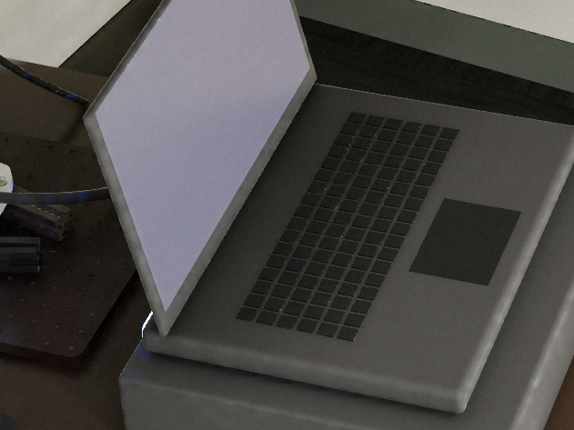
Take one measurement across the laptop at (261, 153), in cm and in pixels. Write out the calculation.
Real size ~ 41.1 cm
Endpoints: (122, 58), (503, 319)
Size in pixels = sqrt((503 - 122)**2 + (319 - 58)**2) = 462 px
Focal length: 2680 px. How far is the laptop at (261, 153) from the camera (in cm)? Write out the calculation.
Distance from the camera = focal length * real size / size in pixels = 2680 * 41.1 / 462 = 238.4 cm
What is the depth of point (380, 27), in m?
4.340
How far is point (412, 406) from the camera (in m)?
2.330
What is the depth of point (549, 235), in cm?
250.4
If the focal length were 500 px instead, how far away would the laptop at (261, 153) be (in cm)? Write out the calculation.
Distance from the camera = focal length * real size / size in pixels = 500 * 41.1 / 462 = 44.5 cm
